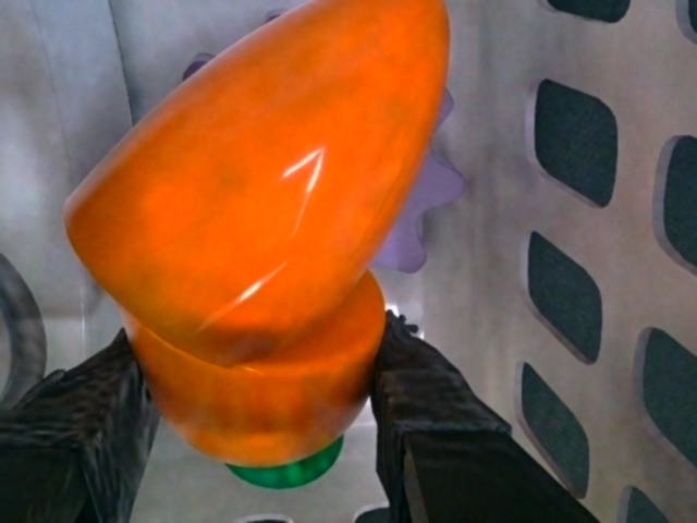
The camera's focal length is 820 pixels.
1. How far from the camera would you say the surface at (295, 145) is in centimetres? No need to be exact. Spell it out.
Nine centimetres.
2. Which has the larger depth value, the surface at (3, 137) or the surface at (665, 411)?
The surface at (665, 411).
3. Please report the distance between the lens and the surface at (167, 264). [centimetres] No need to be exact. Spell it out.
Nine centimetres.
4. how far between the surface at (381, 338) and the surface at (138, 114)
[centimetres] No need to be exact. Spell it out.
Six centimetres.
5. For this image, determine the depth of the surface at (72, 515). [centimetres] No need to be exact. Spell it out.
Nine centimetres.
